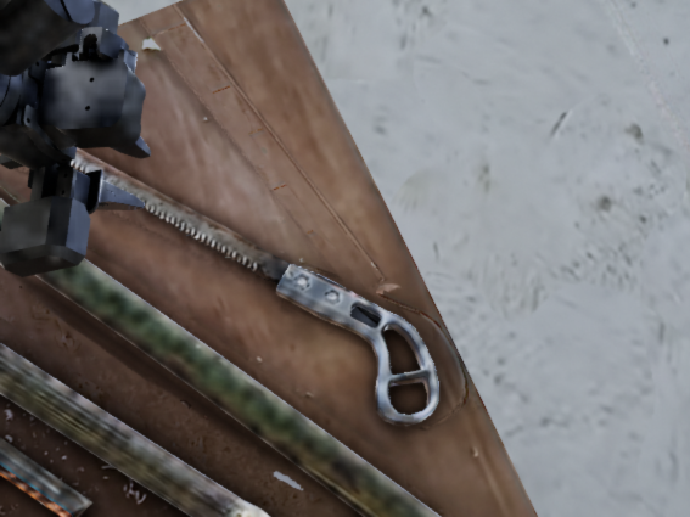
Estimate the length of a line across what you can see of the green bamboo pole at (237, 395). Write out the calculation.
Physical size ≈ 3.0 cm
Edges: (225, 412), (251, 377)
Size in pixels = sqrt((251 - 225)^2 + (412 - 377)^2) = 44 px
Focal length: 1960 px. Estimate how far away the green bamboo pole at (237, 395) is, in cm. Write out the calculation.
Distance from the camera = focal length * physical size / size in pixels = 1960 * 3.0 / 44 = 133.6 cm
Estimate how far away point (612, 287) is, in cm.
227.2
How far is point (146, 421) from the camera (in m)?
1.355
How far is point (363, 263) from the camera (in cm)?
141.0
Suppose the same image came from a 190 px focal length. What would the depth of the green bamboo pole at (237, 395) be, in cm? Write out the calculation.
Distance from the camera = focal length * physical size / size in pixels = 190 * 3.0 / 44 = 13.0 cm
